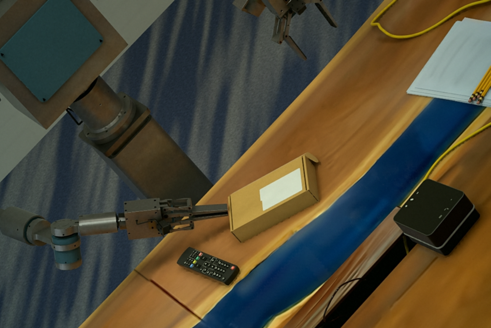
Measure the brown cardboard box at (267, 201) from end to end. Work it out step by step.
Actual span ≈ 21.8 cm
Edge pixels: (230, 222), (315, 175)
Span in the image = √((315 − 230)² + (222 − 175)²) = 97 px
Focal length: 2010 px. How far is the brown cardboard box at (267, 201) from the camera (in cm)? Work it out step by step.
Depth = focal length × actual span / span in the image = 2010 × 21.8 / 97 = 451.7 cm
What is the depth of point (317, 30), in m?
6.160
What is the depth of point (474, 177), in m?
4.142
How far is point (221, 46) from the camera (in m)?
6.424
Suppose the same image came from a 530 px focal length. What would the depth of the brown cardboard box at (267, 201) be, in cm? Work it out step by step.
Depth = focal length × actual span / span in the image = 530 × 21.8 / 97 = 119.1 cm
